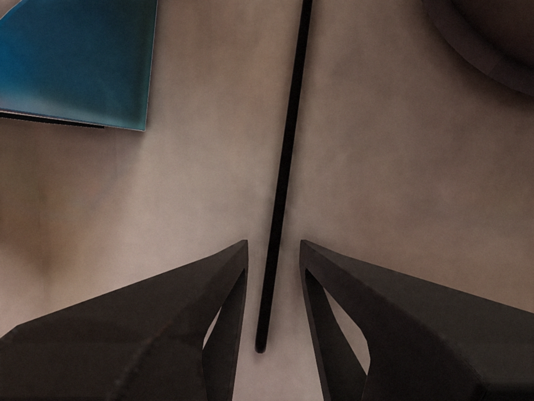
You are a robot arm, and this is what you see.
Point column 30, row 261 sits 151 mm from the gripper's fingertips.
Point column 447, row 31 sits 118 mm from the gripper's fingertips.
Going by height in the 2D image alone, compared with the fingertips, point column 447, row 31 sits higher.
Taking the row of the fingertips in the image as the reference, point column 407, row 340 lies below it.
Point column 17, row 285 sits 153 mm from the gripper's fingertips.
